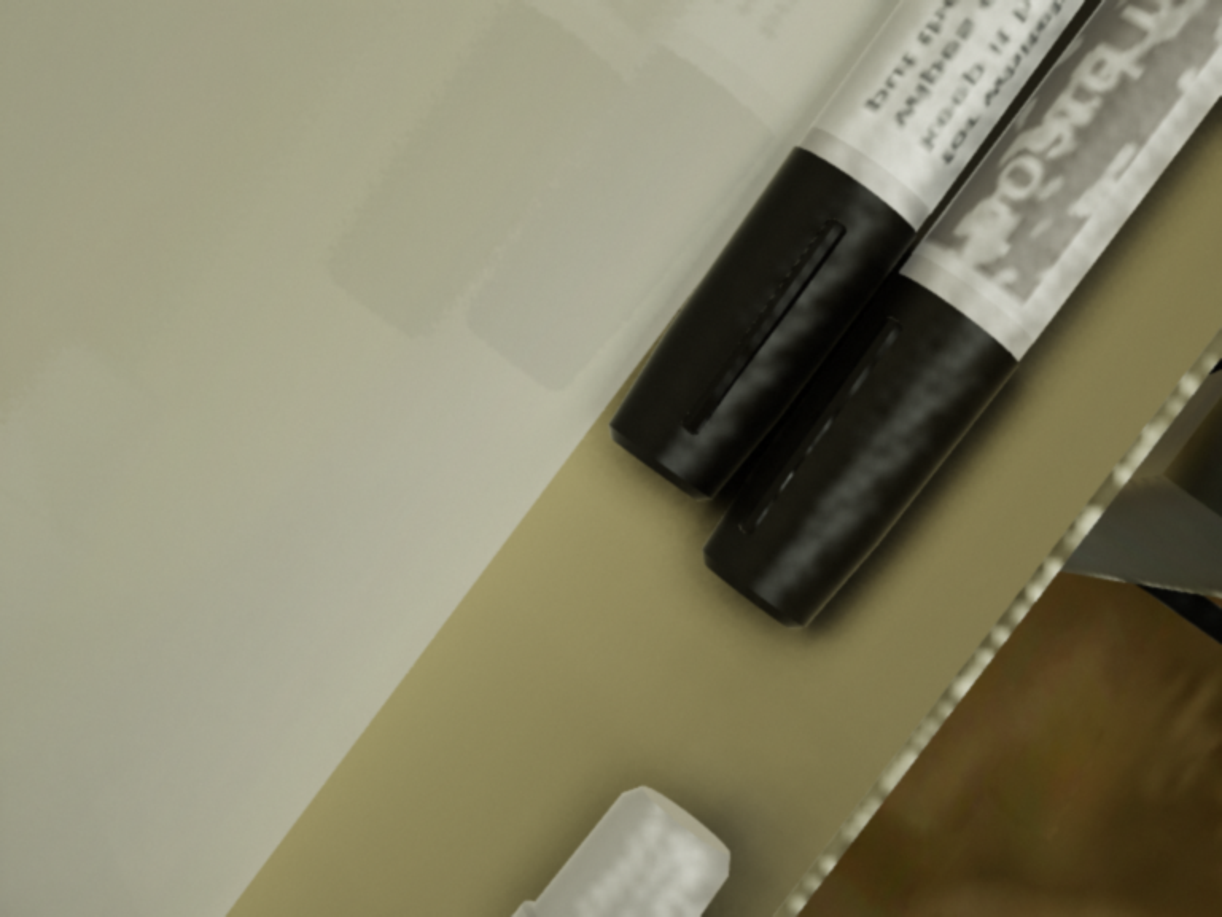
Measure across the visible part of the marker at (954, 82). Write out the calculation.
Physical size ≈ 1.8 cm
Edges: (879, 28), (1000, 116)
Size in the image = √((1000 - 879)² + (116 - 28)²) = 150 px
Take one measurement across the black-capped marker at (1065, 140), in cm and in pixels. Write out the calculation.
Physical size ≈ 1.8 cm
Edges: (1021, 107), (1142, 198)
Size in the image = √((1142 - 1021)² + (198 - 107)²) = 151 px
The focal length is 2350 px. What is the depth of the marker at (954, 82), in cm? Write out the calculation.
Distance from the camera = focal length × physical size / size in the image = 2350 × 1.8 / 150 = 28.2 cm
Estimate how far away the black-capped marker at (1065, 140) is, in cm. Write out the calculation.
Distance from the camera = focal length × physical size / size in the image = 2350 × 1.8 / 151 = 28.0 cm
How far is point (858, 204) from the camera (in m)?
0.27
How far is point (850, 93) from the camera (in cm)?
27.5
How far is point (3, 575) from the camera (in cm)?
17.0
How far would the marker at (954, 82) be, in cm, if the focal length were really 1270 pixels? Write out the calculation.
Distance from the camera = focal length × physical size / size in the image = 1270 × 1.8 / 150 = 15.2 cm
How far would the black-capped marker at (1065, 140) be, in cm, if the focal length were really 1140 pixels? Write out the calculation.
Distance from the camera = focal length × physical size / size in the image = 1140 × 1.8 / 151 = 13.6 cm
